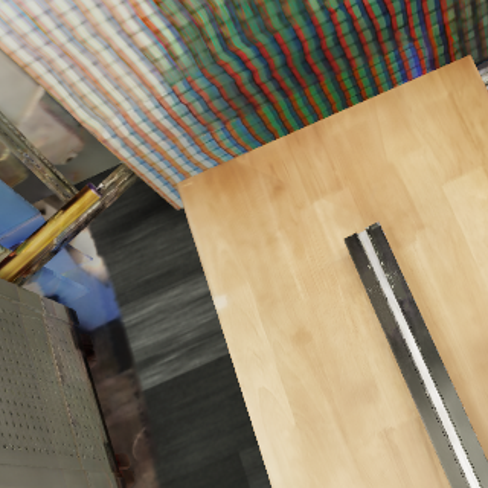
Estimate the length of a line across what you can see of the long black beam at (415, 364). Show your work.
Real span ≈ 6.6 cm
Opposite edges: (401, 371), (439, 354)
Apparent span = sqrt((439 - 401)^2 + (371 - 354)^2) = 42 px
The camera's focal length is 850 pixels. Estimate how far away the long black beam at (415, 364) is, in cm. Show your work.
Depth = focal length * real span / apparent span = 850 * 6.6 / 42 = 133.6 cm
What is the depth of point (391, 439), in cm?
138.3
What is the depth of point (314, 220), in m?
1.527
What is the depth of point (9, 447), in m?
1.681
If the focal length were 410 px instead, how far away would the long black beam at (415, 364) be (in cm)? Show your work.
Depth = focal length * real span / apparent span = 410 * 6.6 / 42 = 64.4 cm
